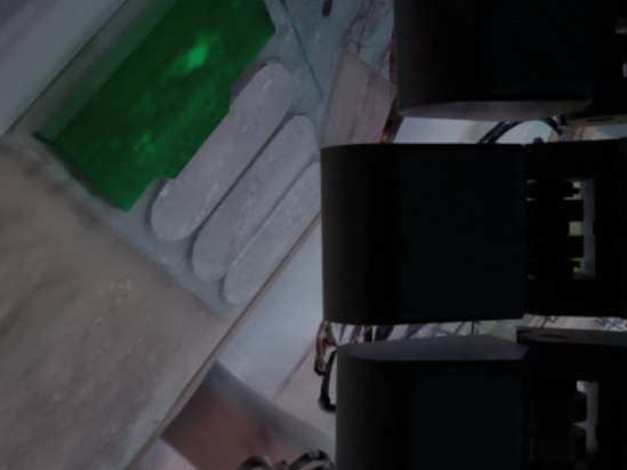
The distance between the lens and point <338, 256> is 0.088m.
The distance between the lens and point <503, 270> is 0.087m.
The distance between the lens and point <443, 82> is 0.083m.
The distance between the lens and point <620, 396> is 0.095m.
